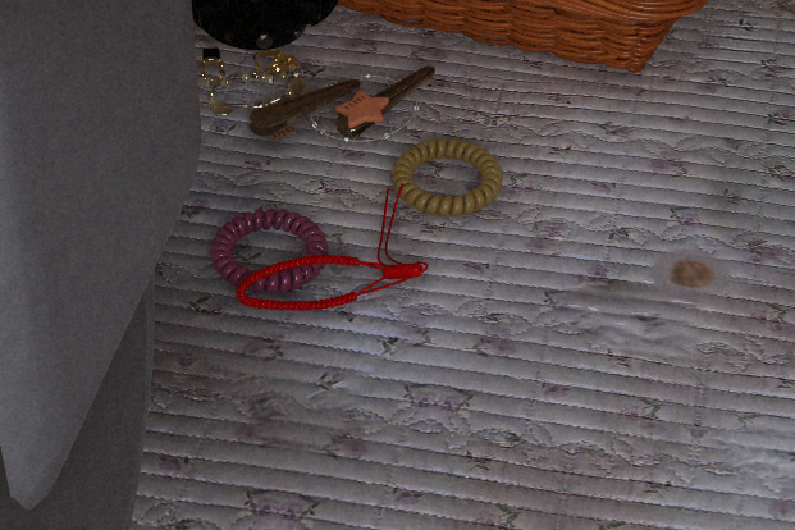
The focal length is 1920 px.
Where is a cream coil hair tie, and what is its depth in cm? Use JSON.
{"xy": [456, 149], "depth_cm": 93.9}
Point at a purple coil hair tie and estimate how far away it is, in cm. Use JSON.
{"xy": [224, 252], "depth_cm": 86.3}
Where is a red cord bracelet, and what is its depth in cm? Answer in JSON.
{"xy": [392, 273], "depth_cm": 85.1}
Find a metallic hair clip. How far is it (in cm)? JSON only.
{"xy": [269, 119], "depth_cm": 93.6}
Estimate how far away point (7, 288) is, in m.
0.301
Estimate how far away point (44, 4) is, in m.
0.294
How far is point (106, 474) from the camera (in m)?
0.378
